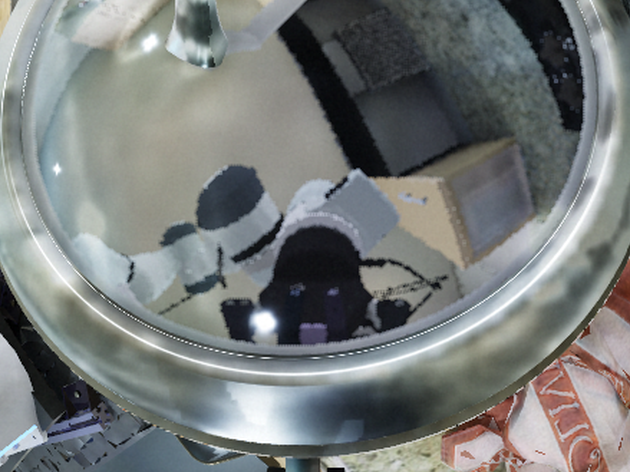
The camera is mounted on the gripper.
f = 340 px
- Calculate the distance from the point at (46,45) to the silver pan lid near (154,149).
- I get 9.8 centimetres.
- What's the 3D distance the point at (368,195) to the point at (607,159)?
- My estimate is 9.0 centimetres.
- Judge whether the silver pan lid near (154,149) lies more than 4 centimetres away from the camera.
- yes
